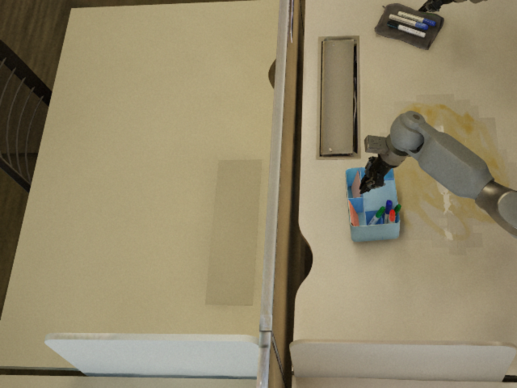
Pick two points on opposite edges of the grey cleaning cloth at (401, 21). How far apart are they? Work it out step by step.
True size: about 20.7 cm
Opposite edges: (381, 15), (437, 34)
Size in the image = sqrt((437 - 381)^2 + (34 - 15)^2) = 59 px
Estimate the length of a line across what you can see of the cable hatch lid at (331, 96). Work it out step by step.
True size: about 10.3 cm
Opposite edges: (321, 96), (352, 97)
Size in the image = sqrt((352 - 321)^2 + (97 - 96)^2) = 31 px
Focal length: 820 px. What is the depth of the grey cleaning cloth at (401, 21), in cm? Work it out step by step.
Distance from the camera = focal length * true size / size in the image = 820 * 20.7 / 59 = 287.7 cm
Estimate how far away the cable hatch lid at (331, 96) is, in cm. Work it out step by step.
Distance from the camera = focal length * true size / size in the image = 820 * 10.3 / 31 = 272.5 cm
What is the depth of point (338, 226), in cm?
245.3
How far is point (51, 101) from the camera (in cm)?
284.7
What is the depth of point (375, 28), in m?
2.798
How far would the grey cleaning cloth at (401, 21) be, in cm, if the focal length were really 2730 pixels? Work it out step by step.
Distance from the camera = focal length * true size / size in the image = 2730 * 20.7 / 59 = 957.8 cm
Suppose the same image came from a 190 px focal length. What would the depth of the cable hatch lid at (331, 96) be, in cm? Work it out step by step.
Distance from the camera = focal length * true size / size in the image = 190 * 10.3 / 31 = 63.1 cm
